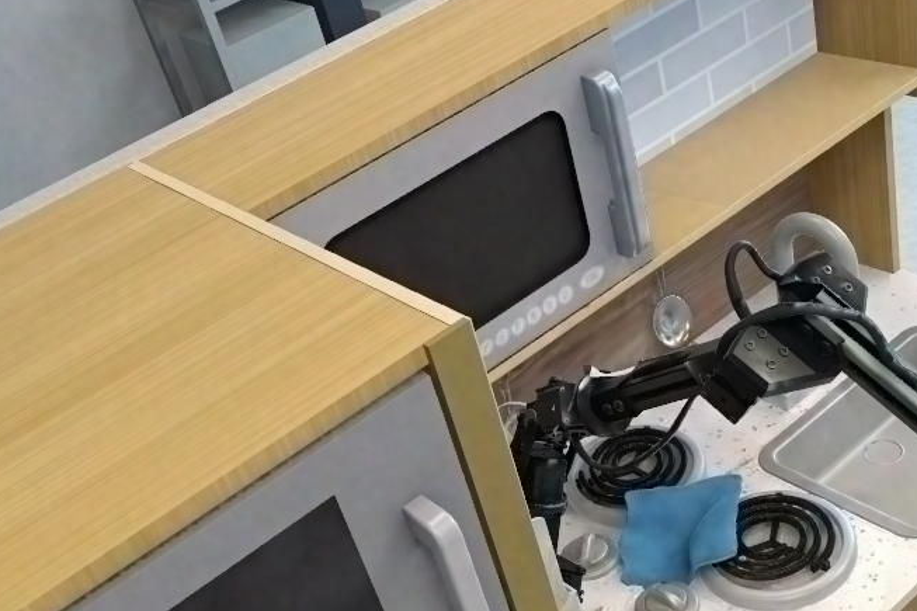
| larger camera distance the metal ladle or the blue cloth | the metal ladle |
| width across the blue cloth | 10.3 centimeters |
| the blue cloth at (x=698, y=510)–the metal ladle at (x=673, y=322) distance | 25.5 centimeters |
